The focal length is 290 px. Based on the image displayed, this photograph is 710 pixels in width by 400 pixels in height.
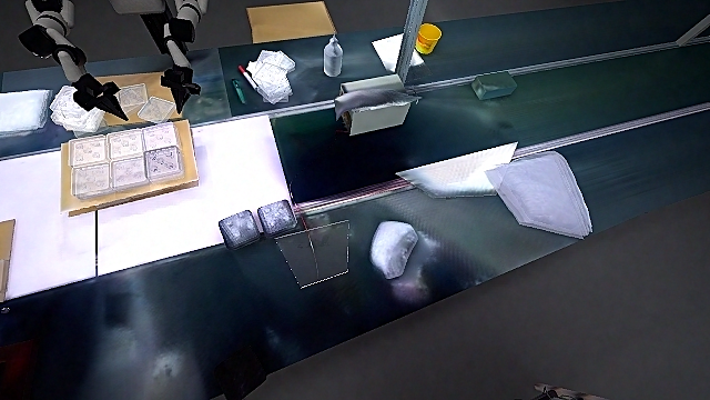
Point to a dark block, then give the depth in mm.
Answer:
[235, 232], 956 mm

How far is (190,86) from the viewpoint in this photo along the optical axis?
965 mm

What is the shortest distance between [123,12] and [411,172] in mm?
1229

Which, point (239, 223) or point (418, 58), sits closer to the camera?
point (239, 223)

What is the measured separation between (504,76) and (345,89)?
0.806 meters

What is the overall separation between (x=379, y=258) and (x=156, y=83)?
114.6cm

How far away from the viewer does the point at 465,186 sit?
3.856ft

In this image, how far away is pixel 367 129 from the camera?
1.215m

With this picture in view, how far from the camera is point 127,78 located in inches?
47.31

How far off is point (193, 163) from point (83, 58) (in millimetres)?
394

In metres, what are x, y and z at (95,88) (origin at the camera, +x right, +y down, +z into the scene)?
(-0.751, -0.323, 0.849)

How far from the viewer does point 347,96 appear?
111.5 cm

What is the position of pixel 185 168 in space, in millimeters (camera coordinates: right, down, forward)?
(-573, -107, 993)

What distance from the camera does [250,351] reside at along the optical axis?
82.9 cm

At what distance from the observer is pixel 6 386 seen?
2.458ft

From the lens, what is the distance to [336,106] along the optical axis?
1.108 meters

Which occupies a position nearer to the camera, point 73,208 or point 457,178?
point 73,208
